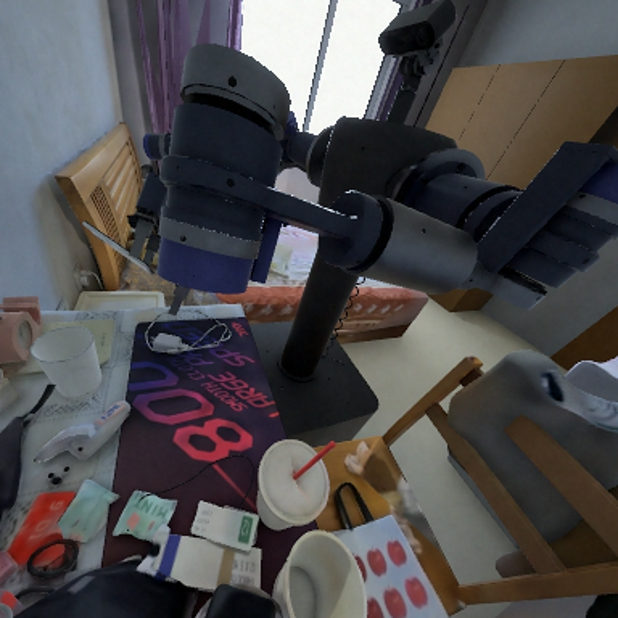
The physical length of the small white packet seen at <206, 519> comes to roughly eighty-six millimetres.
The span of the cup seen at <304, 490> from edge to edge is ninety-eight millimetres.
Measured in 3D, the distance from the cup seen at <304, 490> to the small white packet seen at <206, 519> is one hundred forty-eight millimetres.
